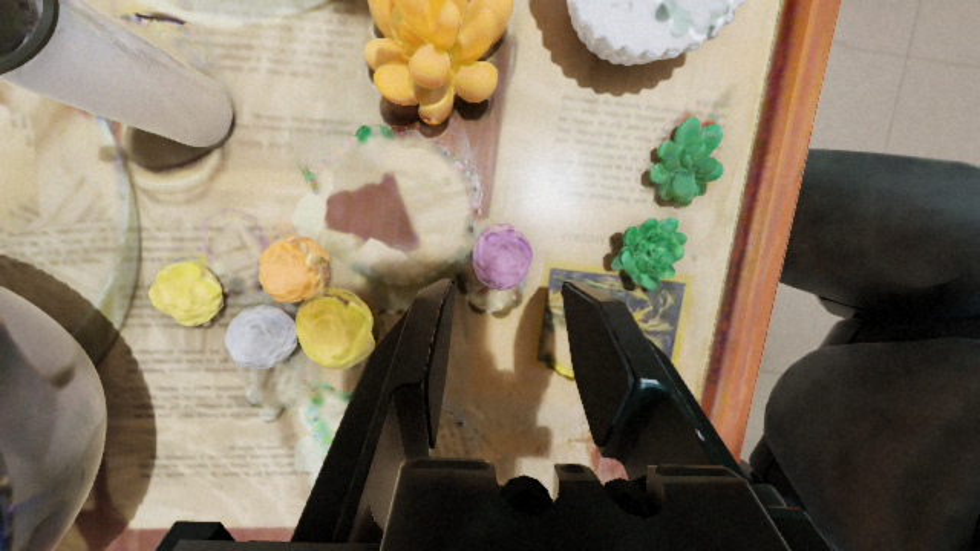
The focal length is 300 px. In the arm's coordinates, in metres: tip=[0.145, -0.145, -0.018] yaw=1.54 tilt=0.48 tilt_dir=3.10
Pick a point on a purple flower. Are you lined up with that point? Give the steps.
Purple flower: pixel (496, 253)
Going straight down, the gripper lands at: (509, 282)
Offset right in the image ≈ -0.006 m
Offset up in the image ≈ 0.012 m
Image right, in the arm's axes = (cos(yaw), sin(yaw)) = (cos(1.54), sin(1.54)) = (0.031, 1.000)
Image up, in the arm's axes = (-sin(yaw), cos(yaw)) = (-1.000, 0.031)
Move = offset right * image right + offset up * image up = -0.006 * (0.031, 1.000) + 0.012 * (-1.000, 0.031) = (-0.012, -0.006) m
Target = tip + move = (0.145, -0.145) + (-0.012, -0.006) = (0.133, -0.151) m
Distance to move = sqrt((-0.012)^2 + (-0.006)^2) = 0.013 m
Lined up (within 0.02 m)? 0.013 < 0.02, so yes
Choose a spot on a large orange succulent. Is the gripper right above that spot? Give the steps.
Large orange succulent: pixel (418, 60)
Going straight down, the gripper lands at: (509, 282)
Offset right in the image ≈ -0.036 m
Offset up in the image ≈ 0.076 m
Image right, in the arm's axes = (cos(yaw), sin(yaw)) = (cos(1.54), sin(1.54)) = (0.031, 1.000)
Image up, in the arm's axes = (-sin(yaw), cos(yaw)) = (-1.000, 0.031)
Move = offset right * image right + offset up * image up = -0.036 * (0.031, 1.000) + 0.076 * (-1.000, 0.031) = (-0.077, -0.034) m
Target = tip + move = (0.145, -0.145) + (-0.077, -0.034) = (0.068, -0.179) m
Distance to move = sqrt((-0.077)^2 + (-0.034)^2) = 0.084 m
Lined up (within 0.02 m)? 0.084 >= 0.02, so no
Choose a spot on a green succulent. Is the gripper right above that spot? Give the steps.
Green succulent: pixel (688, 181)
Going straight down, the gripper lands at: (509, 282)
Offset right in the image ≈ 0.070 m
Offset up in the image ≈ 0.043 m
Image right, in the arm's axes = (cos(yaw), sin(yaw)) = (cos(1.54), sin(1.54)) = (0.031, 1.000)
Image up, in the arm's axes = (-sin(yaw), cos(yaw)) = (-1.000, 0.031)
Move = offset right * image right + offset up * image up = 0.070 * (0.031, 1.000) + 0.043 * (-1.000, 0.031) = (-0.041, 0.071) m
Target = tip + move = (0.145, -0.145) + (-0.041, 0.071) = (0.104, -0.074) m
Distance to move = sqrt((-0.041)^2 + 0.071^2) = 0.082 m
Lined up (within 0.02 m)? 0.082 >= 0.02, so no
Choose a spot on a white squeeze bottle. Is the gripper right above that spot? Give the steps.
White squeeze bottle: pixel (101, 58)
Going straight down, the gripper lands at: (509, 282)
Offset right in the image ≈ -0.116 m
Offset up in the image ≈ 0.059 m
Image right, in the arm's axes = (cos(yaw), sin(yaw)) = (cos(1.54), sin(1.54)) = (0.031, 1.000)
Image up, in the arm's axes = (-sin(yaw), cos(yaw)) = (-1.000, 0.031)
Move = offset right * image right + offset up * image up = -0.116 * (0.031, 1.000) + 0.059 * (-1.000, 0.031) = (-0.063, -0.114) m
Target = tip + move = (0.145, -0.145) + (-0.063, -0.114) = (0.082, -0.259) m
Distance to move = sqrt((-0.063)^2 + (-0.114)^2) = 0.130 m
Lined up (within 0.02 m)? 0.130 >= 0.02, so no
